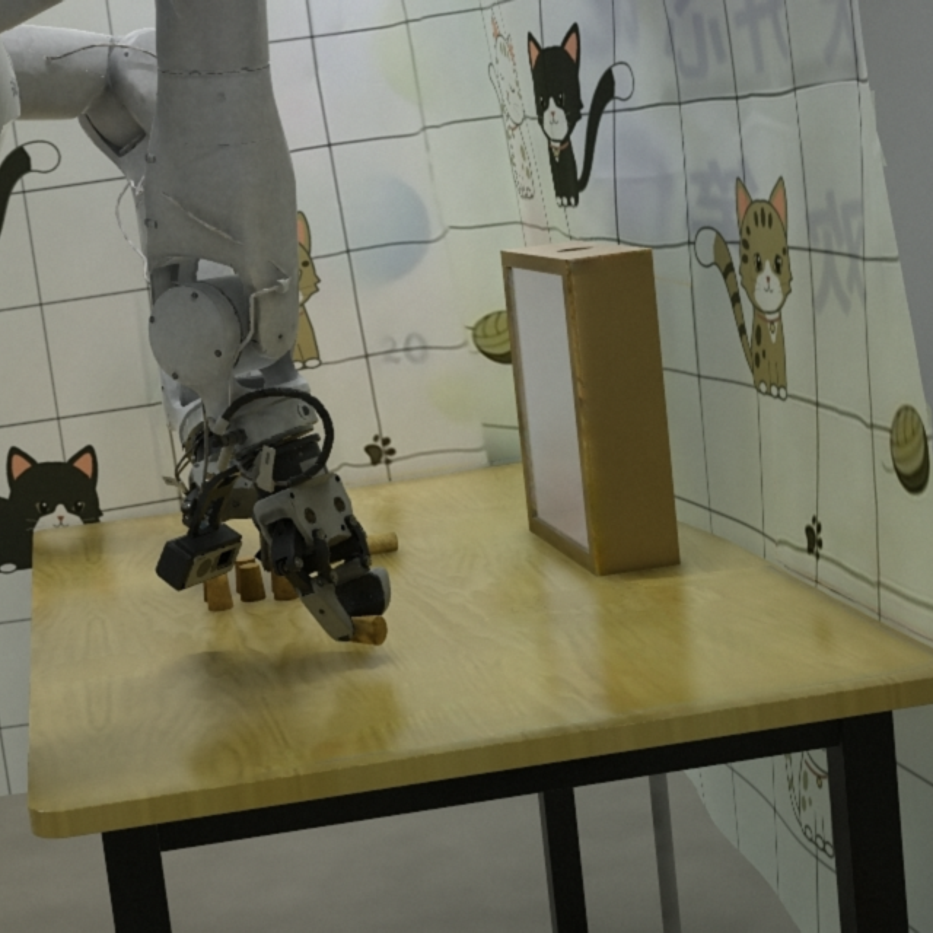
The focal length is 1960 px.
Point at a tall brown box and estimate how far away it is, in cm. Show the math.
Position in the image: (626, 522)
Endpoints: (575, 240), (609, 574)
Span in pixels = sqrt((609 - 575)**2 + (574 - 240)**2) = 336 px
True span ~ 30.2 cm
Distance = focal length * true span / span in pixels = 1960 * 30.2 / 336 = 176.2 cm
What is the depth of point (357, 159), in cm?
216.2
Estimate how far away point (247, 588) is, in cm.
171.1
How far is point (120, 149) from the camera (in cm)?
199.6
